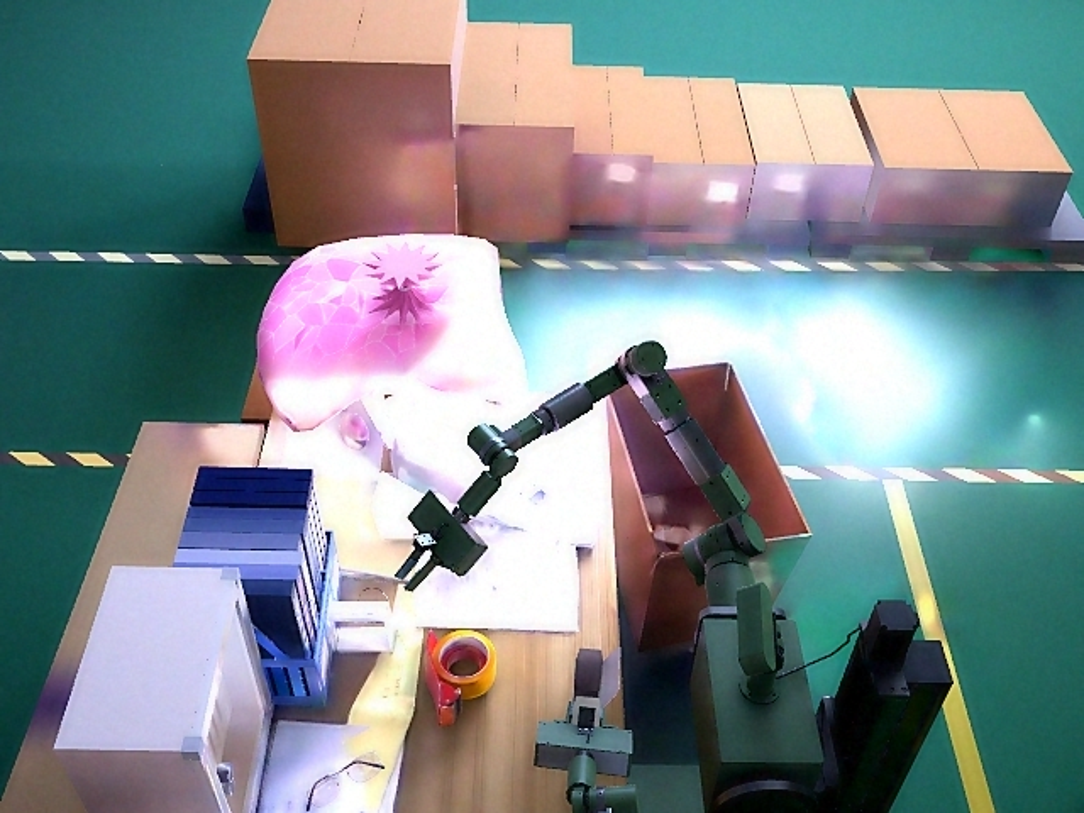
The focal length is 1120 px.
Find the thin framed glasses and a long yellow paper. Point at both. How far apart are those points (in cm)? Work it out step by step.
Thin framed glasses: at (358, 769), depth ≈ 188.6 cm
Long yellow paper: at (380, 707), depth ≈ 197.9 cm
Gap in the image plane ≈ 8.4 cm
Depth gap = 197.9 - 188.6 = 9.3 cm
Straight-line distance = sqrt(gap in the image plane^2 + depth gap^2) = sqrt(8.4^2 + 9.3^2) = 12.5 cm
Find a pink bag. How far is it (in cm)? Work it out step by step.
Pixel: (375, 342)
Edges: (257, 345), (504, 311)
Span in the image = sqrt((504 - 257)^2 + (345 - 311)^2) = 249 px
Actual span ≈ 55.6 cm
Distance from the camera = focal length * actual span / span in the image = 1120 * 55.6 / 249 = 250.1 cm
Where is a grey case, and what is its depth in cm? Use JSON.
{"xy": [156, 710], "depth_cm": 153.0}
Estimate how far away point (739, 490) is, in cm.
214.3
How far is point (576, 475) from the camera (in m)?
2.38
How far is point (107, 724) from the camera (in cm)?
151.4
